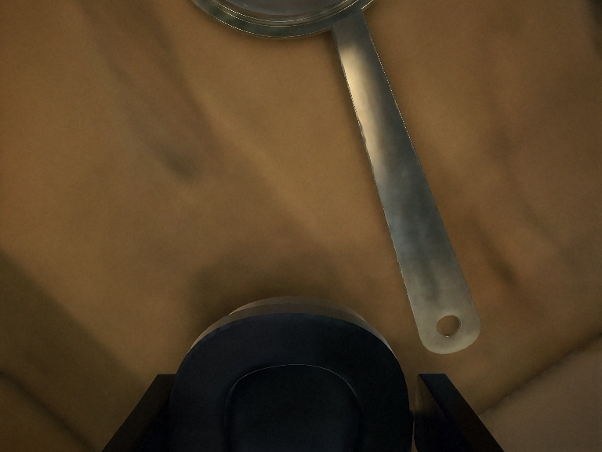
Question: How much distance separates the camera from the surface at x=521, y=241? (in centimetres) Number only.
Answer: 10.1

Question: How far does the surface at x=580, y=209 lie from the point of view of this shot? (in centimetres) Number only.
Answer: 9.9

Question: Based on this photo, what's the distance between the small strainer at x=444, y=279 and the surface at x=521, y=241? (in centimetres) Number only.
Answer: 2.7

